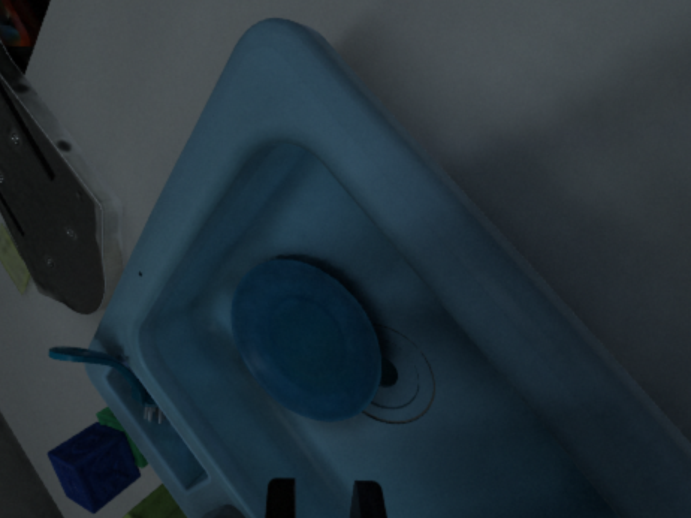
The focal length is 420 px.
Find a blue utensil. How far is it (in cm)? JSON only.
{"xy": [144, 401], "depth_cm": 25.9}
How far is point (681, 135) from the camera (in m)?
0.153
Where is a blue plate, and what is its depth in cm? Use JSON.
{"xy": [337, 354], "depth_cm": 22.7}
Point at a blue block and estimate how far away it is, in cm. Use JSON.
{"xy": [86, 454], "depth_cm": 38.4}
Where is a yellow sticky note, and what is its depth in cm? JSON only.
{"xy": [21, 274], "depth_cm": 52.8}
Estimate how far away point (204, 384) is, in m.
0.262
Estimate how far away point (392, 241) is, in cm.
12.6
